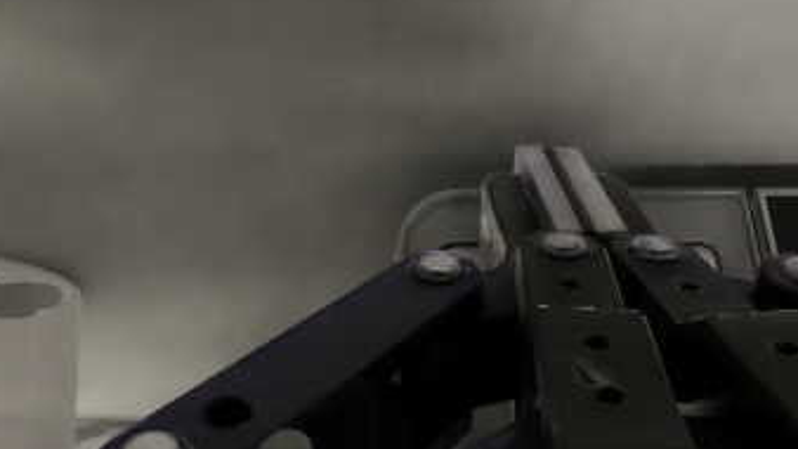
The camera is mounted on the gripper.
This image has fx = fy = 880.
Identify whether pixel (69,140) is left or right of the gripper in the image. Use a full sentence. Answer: To line up with pixel (69,140), the gripper must shift left.
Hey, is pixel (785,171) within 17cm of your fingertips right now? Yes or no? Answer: Yes
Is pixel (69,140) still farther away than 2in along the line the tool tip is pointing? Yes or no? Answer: No
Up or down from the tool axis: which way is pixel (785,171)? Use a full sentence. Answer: In the tool frame, pointing straight at pixel (785,171) requires the gripper to move down.
